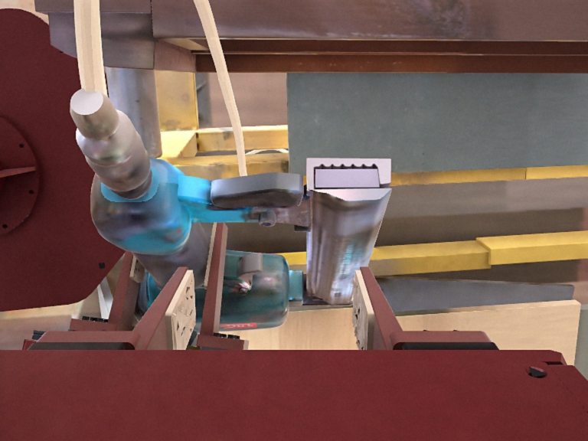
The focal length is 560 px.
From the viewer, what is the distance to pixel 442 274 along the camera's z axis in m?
1.427

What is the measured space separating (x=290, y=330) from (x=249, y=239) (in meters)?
0.629

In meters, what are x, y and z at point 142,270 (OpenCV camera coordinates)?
(-0.091, 0.030, 0.338)

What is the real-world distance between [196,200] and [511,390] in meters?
0.169

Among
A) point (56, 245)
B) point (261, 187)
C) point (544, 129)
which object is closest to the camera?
point (261, 187)

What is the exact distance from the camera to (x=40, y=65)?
100.6 cm

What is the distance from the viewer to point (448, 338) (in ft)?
0.469

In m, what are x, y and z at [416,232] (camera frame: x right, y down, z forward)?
(0.305, 0.029, 1.391)

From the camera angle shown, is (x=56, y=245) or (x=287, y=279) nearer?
(x=287, y=279)

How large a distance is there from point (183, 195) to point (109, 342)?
118mm

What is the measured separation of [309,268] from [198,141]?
795mm

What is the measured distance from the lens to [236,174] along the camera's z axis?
0.734m

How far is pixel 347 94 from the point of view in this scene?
27.57 inches

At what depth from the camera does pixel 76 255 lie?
1.102 meters

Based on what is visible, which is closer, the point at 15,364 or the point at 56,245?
the point at 15,364

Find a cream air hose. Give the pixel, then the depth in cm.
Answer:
[91,56], 18.1 cm

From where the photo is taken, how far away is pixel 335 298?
0.390 meters

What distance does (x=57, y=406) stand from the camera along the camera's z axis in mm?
111
